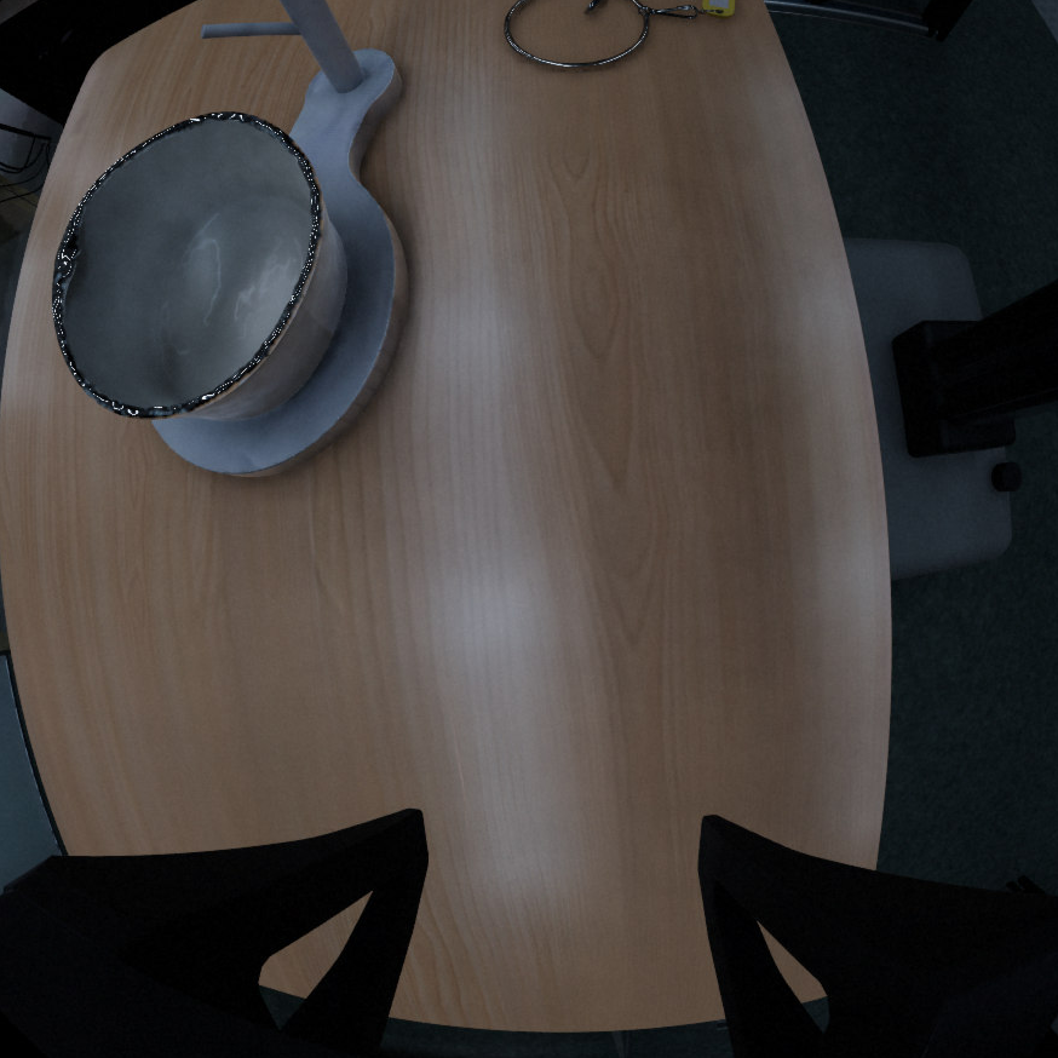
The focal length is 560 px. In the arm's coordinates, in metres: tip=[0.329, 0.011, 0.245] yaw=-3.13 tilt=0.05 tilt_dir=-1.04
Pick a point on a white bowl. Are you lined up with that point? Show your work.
White bowl: at (213, 210)
Where the gripper would land: (585, 654)
Error right in the image: about -0.191 m
Error up in the image: about 0.214 m
Image right, in the arm's axes = (cos(yaw), sin(yaw)) = (cos(-3.13), sin(-3.13)) = (-1.000, -0.012)
Image up, in the arm's axes = (-sin(yaw), cos(yaw)) = (0.012, -1.000)
Move = error right * image right + error up * image up = -0.191 * (-1.000, -0.012) + 0.214 * (0.012, -1.000) = (0.194, -0.212) m
Target = tip + move = (0.329, 0.011) + (0.194, -0.212) = (0.523, -0.201) m
Length of the move = sqrt(0.194^2 + (-0.212)^2) = 0.287 m
Lined up (within 0.02 m)? 0.287 >= 0.02, so no
